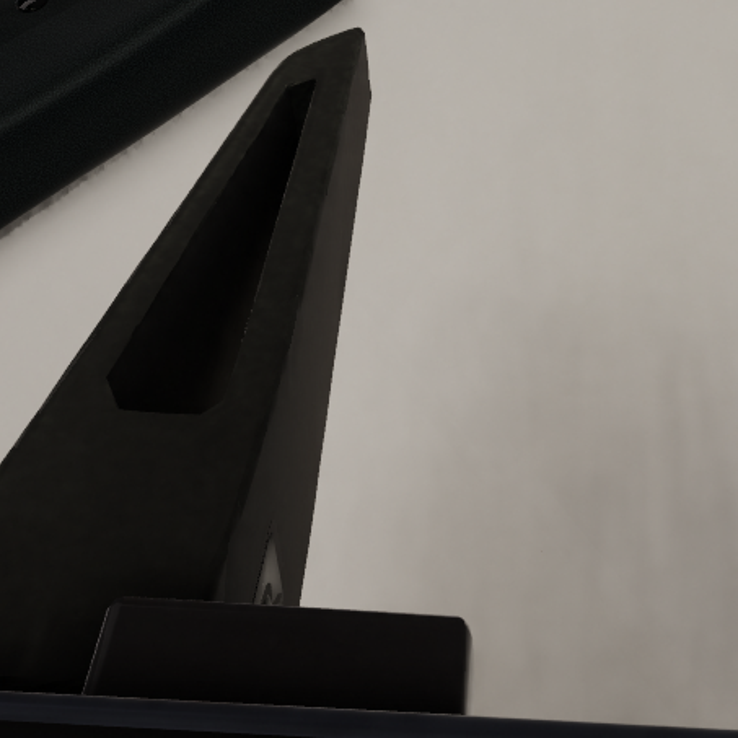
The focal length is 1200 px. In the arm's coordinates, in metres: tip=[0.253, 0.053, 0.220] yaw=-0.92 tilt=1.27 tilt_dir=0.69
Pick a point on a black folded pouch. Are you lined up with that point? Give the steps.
Black folded pouch: pixel (118, 17)
Going straight down, the gripper lands at: (677, 569)
Gap right in the image: about -0.165 m
Gap up in the image: about 0.158 m
Image right, in the arm's axes = (cos(yaw), sin(yaw)) = (cos(-0.92), sin(-0.92)) = (0.606, -0.796)
Image up, in the arm's axes = (-sin(yaw), cos(yaw)) = (0.796, 0.606)
Move = gap right * image right + gap up * image up = -0.165 * (0.606, -0.796) + 0.158 * (0.796, 0.606) = (0.026, 0.227) m
Target = tip + move = (0.253, 0.053) + (0.026, 0.227) = (0.279, 0.280) m
Distance to move = sqrt(0.026^2 + 0.227^2) = 0.228 m
Lined up (within 0.02 m)? 0.228 >= 0.02, so no
